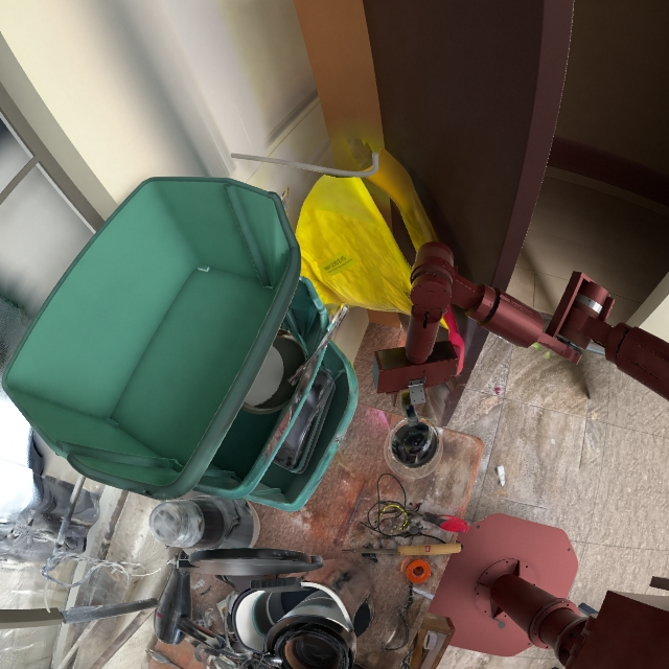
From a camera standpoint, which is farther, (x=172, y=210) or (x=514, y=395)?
(x=514, y=395)

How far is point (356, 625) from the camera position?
1.679ft

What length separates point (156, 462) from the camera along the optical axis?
34.9 centimetres

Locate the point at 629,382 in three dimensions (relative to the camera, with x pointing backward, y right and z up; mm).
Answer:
(-1342, 1599, -258)

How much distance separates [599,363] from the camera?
4.718 ft

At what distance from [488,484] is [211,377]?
4.470 feet

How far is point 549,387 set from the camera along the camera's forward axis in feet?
4.771

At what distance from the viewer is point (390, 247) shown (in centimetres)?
63.6

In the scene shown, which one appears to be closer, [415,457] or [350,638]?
[350,638]

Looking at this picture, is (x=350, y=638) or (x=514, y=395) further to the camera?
(x=514, y=395)

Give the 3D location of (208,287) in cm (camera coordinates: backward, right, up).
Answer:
(-52.4, -20.5, 7.6)

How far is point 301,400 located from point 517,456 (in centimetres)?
130.5

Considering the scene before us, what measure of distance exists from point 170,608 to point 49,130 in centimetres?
92.7

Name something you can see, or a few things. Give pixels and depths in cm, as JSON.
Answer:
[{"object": "black coffee maker", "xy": [338, 609], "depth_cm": 41.8}, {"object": "green basket", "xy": [161, 358], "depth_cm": 47.5}, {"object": "black hair dryer", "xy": [176, 617], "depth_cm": 52.7}]

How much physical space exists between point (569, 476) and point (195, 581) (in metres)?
1.556

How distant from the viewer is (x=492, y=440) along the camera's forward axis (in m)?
1.404

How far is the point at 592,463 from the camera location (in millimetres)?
1222

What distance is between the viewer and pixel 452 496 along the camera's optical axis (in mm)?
646
